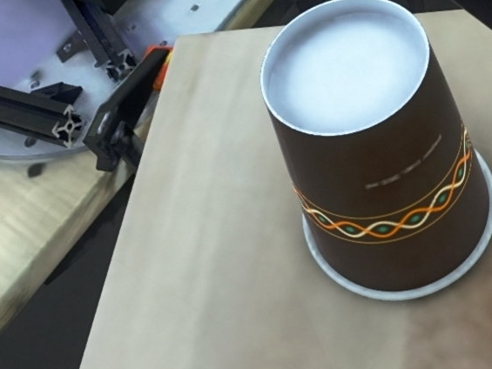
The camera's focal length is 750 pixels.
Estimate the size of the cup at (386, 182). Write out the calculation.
Real size ≈ 13.0 cm
Edges: (306, 10), (437, 290)
Apparent size = √((437 - 306)² + (290 - 10)²) = 309 px
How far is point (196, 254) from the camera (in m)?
0.362
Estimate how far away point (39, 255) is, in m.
0.526
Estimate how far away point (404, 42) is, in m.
0.266
